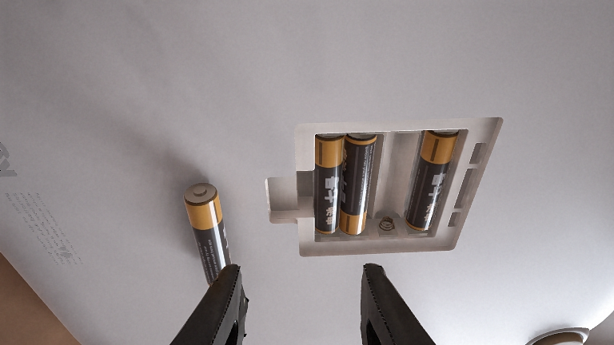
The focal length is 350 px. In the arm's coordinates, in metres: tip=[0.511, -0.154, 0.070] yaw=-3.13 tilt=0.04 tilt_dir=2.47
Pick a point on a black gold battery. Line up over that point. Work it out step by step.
Black gold battery: pixel (420, 200)
Going straight down, the gripper lands at: (298, 193)
Error right in the picture ~ 0.044 m
Error up in the picture ~ 0.003 m
Picture right, in the arm's axes = (cos(yaw), sin(yaw)) = (cos(-3.13), sin(-3.13)) = (-1.000, -0.012)
Picture up, in the arm's axes = (-sin(yaw), cos(yaw)) = (0.012, -1.000)
Move = error right * picture right + error up * picture up = 0.044 * (-1.000, -0.012) + 0.003 * (0.012, -1.000) = (-0.044, -0.004) m
Goal = tip + move = (0.511, -0.154) + (-0.044, -0.004) = (0.467, -0.158) m
Length of the move = sqrt((-0.044)**2 + (-0.004)**2) = 0.044 m
Lined up already (within 0.02 m)? 0.044 >= 0.02, so no
